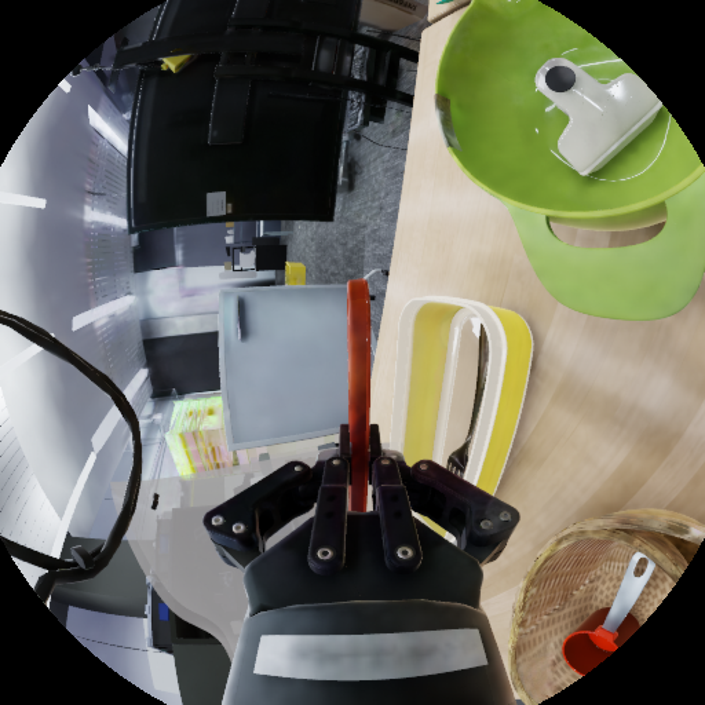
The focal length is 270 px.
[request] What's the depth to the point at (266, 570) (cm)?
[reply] The point at (266, 570) sits about 6.8 cm away.
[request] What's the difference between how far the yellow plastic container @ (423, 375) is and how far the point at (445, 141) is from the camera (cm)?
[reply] Depth difference is 14.5 cm.
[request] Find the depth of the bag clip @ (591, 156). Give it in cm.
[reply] Estimated at 9.1 cm.
